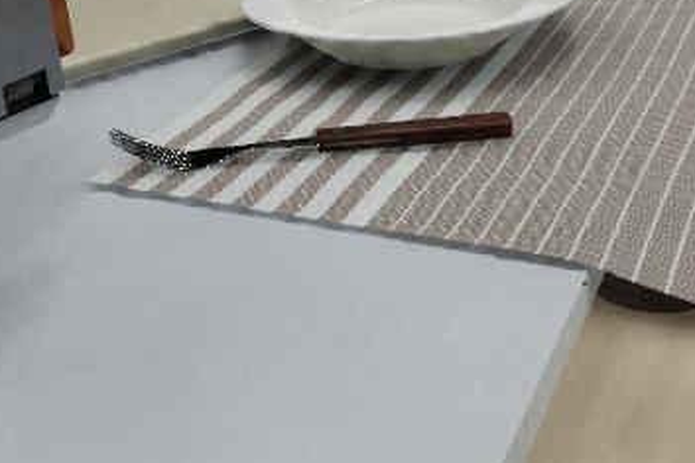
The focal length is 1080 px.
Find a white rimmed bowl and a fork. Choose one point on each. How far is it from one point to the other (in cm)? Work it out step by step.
White rimmed bowl: pixel (487, 2), depth: about 71.6 cm
Fork: pixel (396, 132), depth: about 54.3 cm
Gap across the image: about 12.3 cm
Depth gap = 71.6 - 54.3 = 17.3 cm
Distance = sqrt(gap across the image^2 + depth gap^2) = sqrt(12.3^2 + 17.3^2) = 21.2 cm
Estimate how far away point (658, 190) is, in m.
0.485
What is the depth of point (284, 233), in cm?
48.4
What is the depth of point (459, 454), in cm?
33.9
